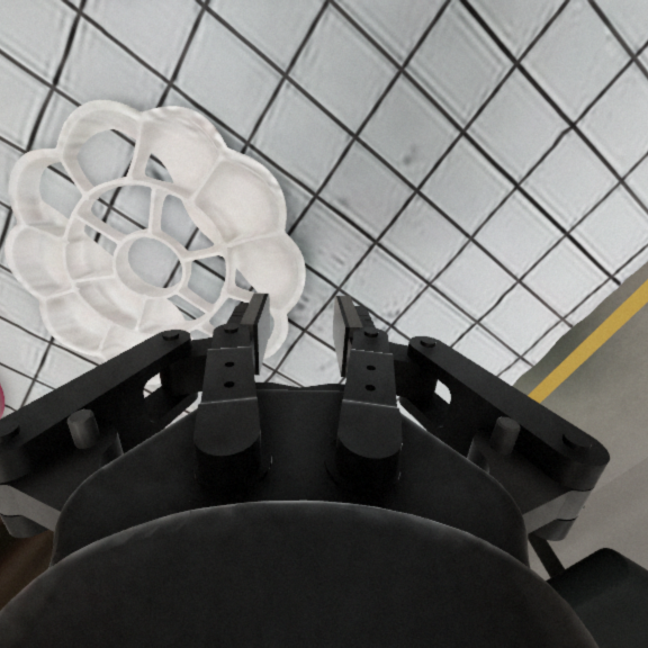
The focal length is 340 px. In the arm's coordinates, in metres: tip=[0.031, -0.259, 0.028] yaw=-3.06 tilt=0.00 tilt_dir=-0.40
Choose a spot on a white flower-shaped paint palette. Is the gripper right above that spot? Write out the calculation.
White flower-shaped paint palette: at (46, 254)
Spot straight below the gripper: (303, 277)
Gap right in the image: about -0.165 m
Gap up in the image: about 0.006 m
Image right, in the arm's axes = (cos(yaw), sin(yaw)) = (cos(-3.06), sin(-3.06)) = (-0.997, -0.082)
Image up, in the arm's axes = (-sin(yaw), cos(yaw)) = (0.082, -0.997)
Move = gap right * image right + gap up * image up = -0.165 * (-0.997, -0.082) + 0.006 * (0.082, -0.997) = (0.165, 0.008) m
New position = tip + move = (0.031, -0.259) + (0.165, 0.008) = (0.196, -0.251) m
Distance to move = sqrt(0.165^2 + 0.008^2) = 0.165 m
Lined up (within 0.02 m)? 0.165 >= 0.02, so no
